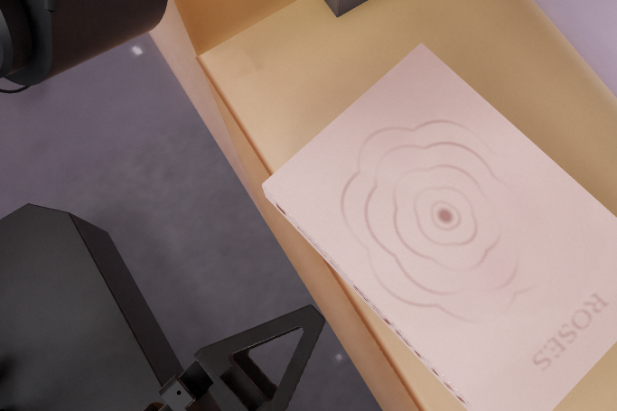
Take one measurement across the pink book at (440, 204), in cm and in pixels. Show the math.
Real size ≈ 23.4 cm
Edges: (348, 107), (593, 366)
Size in pixels = sqrt((593 - 348)^2 + (366 - 107)^2) = 357 px
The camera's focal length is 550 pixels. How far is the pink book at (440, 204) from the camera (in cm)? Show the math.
Distance from the camera = focal length * real size / size in pixels = 550 * 23.4 / 357 = 36.1 cm
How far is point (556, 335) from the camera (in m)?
0.356
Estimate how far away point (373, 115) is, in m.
0.398
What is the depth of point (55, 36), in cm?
17.9
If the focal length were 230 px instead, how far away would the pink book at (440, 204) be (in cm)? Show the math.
Distance from the camera = focal length * real size / size in pixels = 230 * 23.4 / 357 = 15.1 cm
